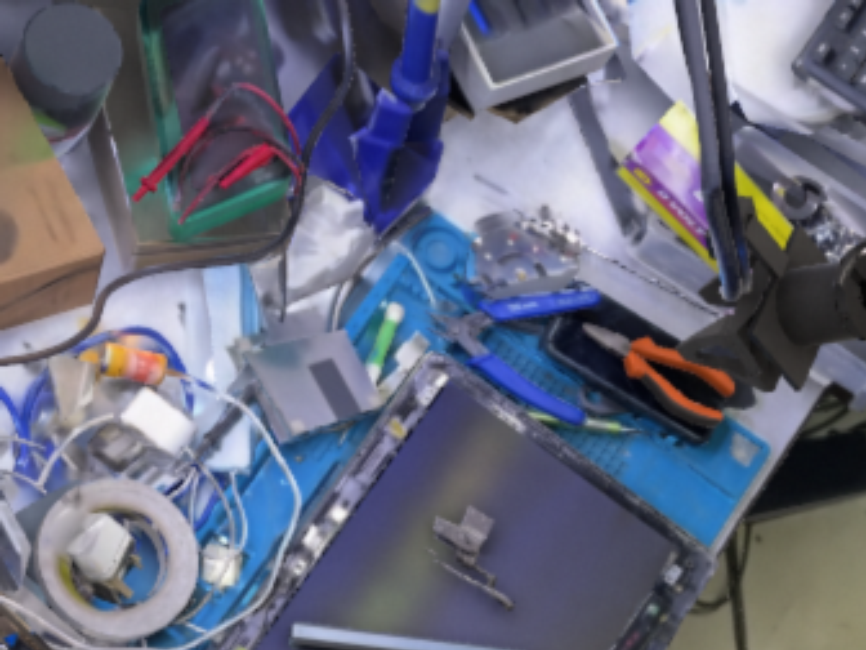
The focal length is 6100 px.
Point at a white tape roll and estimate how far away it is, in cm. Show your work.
Position in the image: (184, 566)
Opposite edges: (57, 500), (175, 618)
Apparent span = √((175 - 57)² + (618 - 500)²) = 167 px
Actual span ≈ 11.7 cm
Distance from the camera = focal length × actual span / apparent span = 6100 × 11.7 / 167 = 427.4 cm
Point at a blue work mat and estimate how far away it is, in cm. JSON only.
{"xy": [681, 483], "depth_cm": 450.9}
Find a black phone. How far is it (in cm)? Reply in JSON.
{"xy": [563, 352], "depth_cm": 448.6}
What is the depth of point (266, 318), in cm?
444.7
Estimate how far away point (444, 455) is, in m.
4.438
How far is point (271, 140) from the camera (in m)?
4.380
